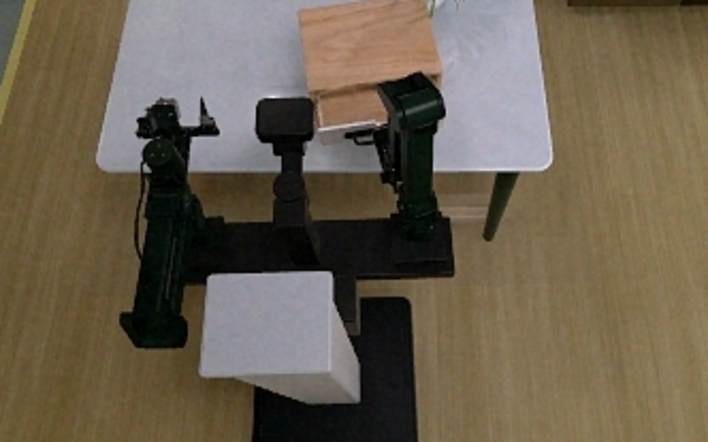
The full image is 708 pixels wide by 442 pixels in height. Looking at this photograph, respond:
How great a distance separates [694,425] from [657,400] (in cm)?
14.1

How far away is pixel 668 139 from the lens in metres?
2.34

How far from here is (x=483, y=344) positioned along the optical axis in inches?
82.19

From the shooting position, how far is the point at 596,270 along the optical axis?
2.16 m

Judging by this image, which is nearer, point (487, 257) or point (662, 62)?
point (487, 257)

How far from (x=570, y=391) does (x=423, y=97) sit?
152.0cm

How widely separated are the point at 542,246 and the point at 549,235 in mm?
55

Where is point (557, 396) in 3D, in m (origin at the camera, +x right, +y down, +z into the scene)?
(0.742, 0.636, 2.008)

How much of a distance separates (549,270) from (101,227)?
6.028 ft

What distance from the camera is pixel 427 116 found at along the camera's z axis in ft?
3.06

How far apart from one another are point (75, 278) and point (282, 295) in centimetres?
176.7

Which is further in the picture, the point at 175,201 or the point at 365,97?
the point at 365,97

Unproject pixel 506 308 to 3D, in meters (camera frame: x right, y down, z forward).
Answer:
(0.590, 0.337, 2.130)

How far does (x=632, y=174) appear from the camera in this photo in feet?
7.53

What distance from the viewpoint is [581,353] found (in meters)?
2.06

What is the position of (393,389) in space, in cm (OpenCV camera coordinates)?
(12.9, 54.4, 180.0)

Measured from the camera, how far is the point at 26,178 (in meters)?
2.45

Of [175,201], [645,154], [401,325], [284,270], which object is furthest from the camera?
[645,154]

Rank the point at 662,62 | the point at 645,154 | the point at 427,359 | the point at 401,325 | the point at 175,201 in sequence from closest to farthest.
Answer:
the point at 175,201
the point at 401,325
the point at 427,359
the point at 645,154
the point at 662,62

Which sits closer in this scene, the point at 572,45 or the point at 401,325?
the point at 401,325

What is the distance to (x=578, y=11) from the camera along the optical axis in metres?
2.60

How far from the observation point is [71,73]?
263.4 cm

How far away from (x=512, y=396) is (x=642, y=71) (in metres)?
1.57
